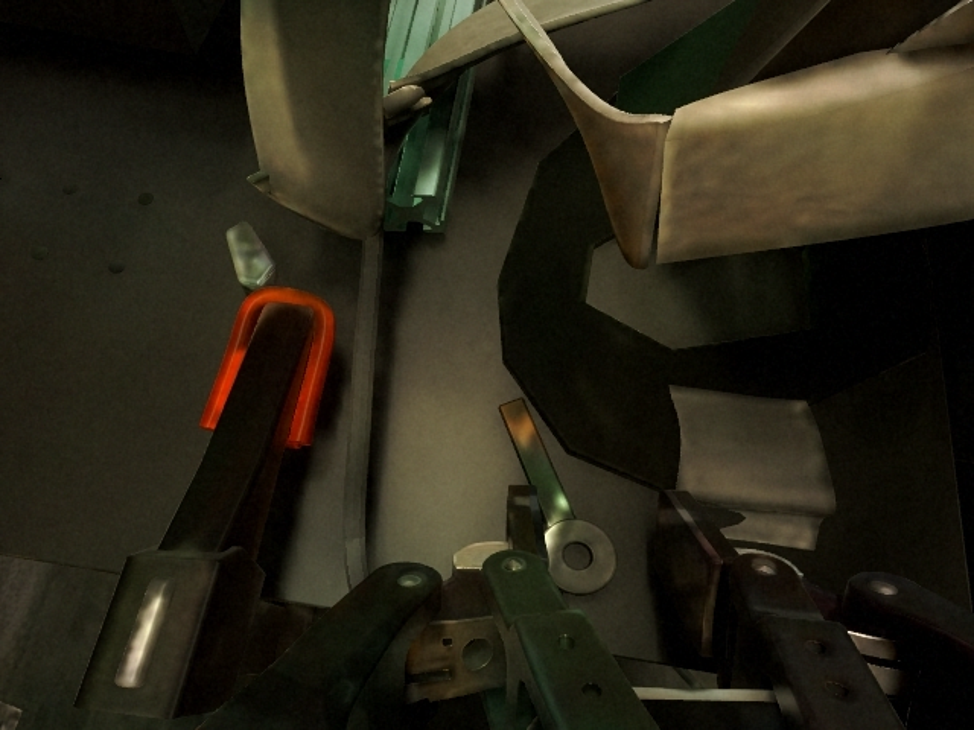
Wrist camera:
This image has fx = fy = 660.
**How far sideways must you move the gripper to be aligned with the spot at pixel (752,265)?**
Right 0.06 m

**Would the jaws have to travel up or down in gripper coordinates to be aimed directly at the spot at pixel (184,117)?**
Up

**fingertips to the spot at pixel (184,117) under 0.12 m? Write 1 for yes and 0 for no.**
0

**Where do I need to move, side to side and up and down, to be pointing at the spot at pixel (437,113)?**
Left 0.04 m, up 0.11 m

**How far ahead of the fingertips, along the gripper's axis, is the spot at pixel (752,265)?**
0.06 m

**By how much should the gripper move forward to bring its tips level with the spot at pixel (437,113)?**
0.07 m

